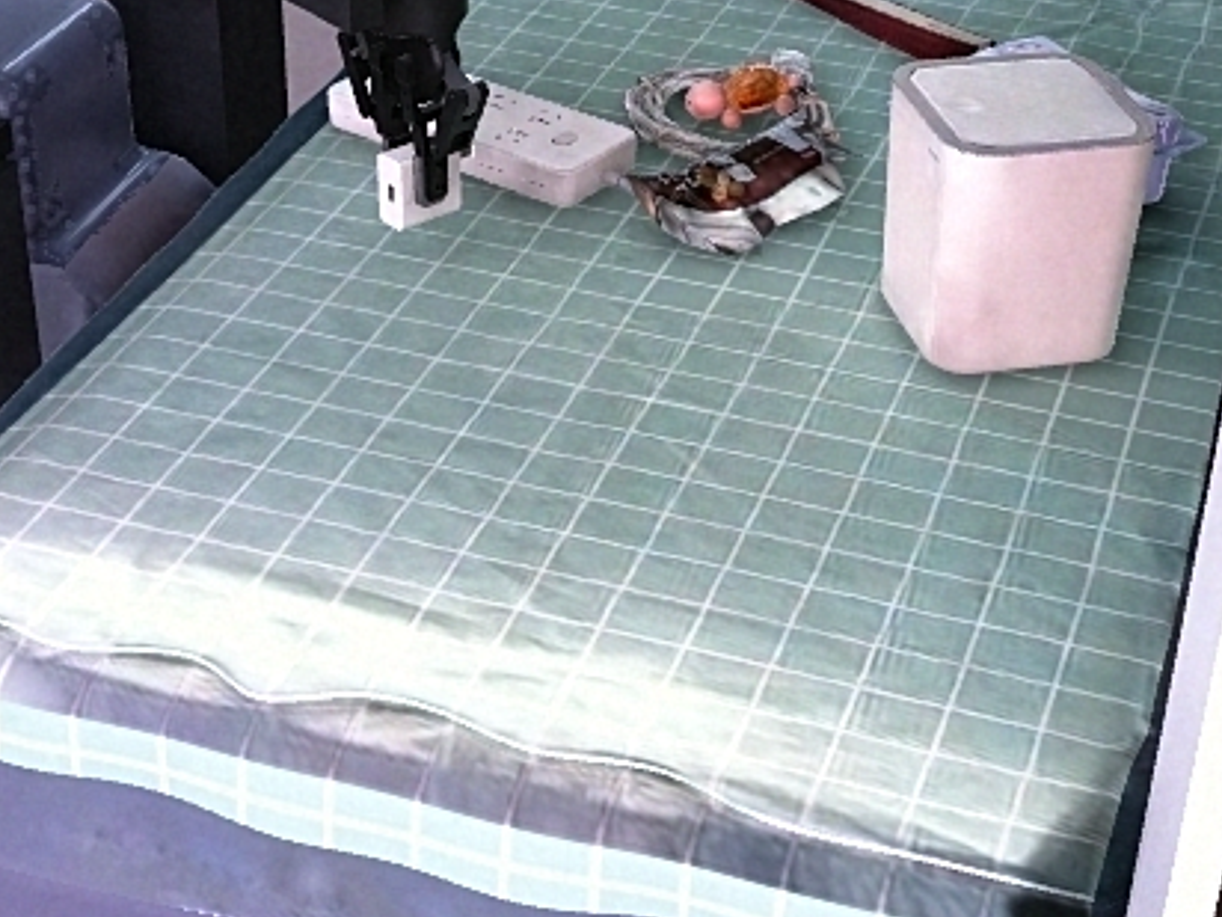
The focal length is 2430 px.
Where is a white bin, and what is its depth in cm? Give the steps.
Pixel: (992, 218)
Opposite edges: (1011, 370), (1027, 53)
Size in the image = √((1027 − 1011)² + (370 − 53)²) = 317 px
Actual size ≈ 20.6 cm
Distance from the camera = focal length × actual size ÷ size in the image = 2430 × 20.6 ÷ 317 = 157.9 cm
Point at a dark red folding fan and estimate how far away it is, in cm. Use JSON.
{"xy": [912, 28], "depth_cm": 195.2}
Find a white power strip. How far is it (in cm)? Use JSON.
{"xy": [505, 149], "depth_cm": 172.1}
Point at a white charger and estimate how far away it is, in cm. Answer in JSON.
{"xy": [395, 212], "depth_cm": 160.7}
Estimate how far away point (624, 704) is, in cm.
125.6
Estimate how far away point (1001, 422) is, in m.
1.500
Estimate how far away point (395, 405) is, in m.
1.491
